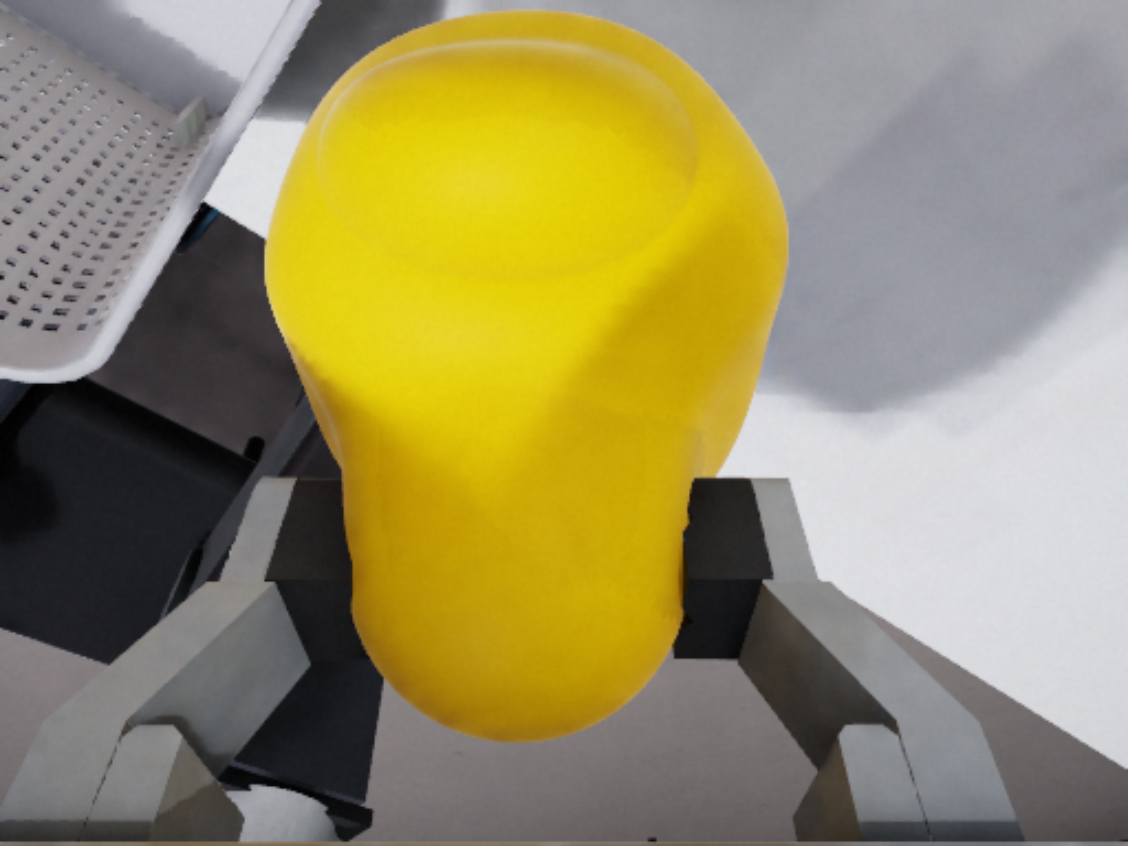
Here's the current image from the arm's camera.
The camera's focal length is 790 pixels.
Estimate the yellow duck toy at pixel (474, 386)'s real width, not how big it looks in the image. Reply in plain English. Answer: The yellow duck toy at pixel (474, 386) is approximately 6.4 cm in width.
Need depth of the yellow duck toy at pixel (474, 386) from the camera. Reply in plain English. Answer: From the viewpoint of this photo, the yellow duck toy at pixel (474, 386) is 8.5 cm away.
